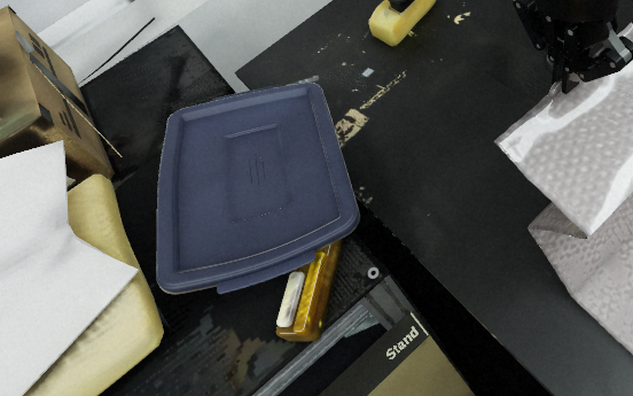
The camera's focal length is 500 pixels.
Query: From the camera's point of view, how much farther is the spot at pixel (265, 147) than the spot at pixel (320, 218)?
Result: 135 millimeters.
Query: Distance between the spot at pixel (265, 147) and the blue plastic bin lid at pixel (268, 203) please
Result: 119 millimeters.
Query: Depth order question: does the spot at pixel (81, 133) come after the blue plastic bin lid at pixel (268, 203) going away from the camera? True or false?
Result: True.
